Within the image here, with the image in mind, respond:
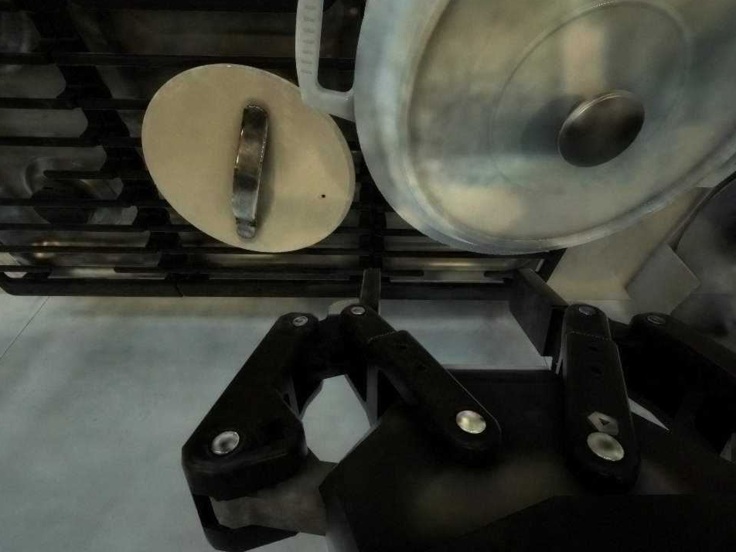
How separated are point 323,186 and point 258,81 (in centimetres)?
10.7

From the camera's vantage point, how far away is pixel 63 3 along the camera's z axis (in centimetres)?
28.3

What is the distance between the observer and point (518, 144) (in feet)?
0.671

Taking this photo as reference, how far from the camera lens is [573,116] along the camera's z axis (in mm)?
169

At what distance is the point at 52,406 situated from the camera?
0.447m

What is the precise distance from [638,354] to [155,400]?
1.689ft

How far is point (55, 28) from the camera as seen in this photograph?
296 mm

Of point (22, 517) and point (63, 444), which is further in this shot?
point (63, 444)

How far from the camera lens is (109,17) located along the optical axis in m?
0.321

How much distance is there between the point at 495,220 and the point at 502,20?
0.117 meters

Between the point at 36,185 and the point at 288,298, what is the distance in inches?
13.49

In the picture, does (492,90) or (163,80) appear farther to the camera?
(163,80)

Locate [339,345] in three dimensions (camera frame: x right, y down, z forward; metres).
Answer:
(-0.010, 0.023, 0.117)

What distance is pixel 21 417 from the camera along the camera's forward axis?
0.437 meters

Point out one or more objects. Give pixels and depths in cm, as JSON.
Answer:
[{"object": "dutch oven", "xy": [322, 100], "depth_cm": 21.3}]

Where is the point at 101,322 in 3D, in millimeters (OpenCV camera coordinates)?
(-403, 71, 536)

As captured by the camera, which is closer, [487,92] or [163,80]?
[487,92]

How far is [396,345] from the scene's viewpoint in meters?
0.094
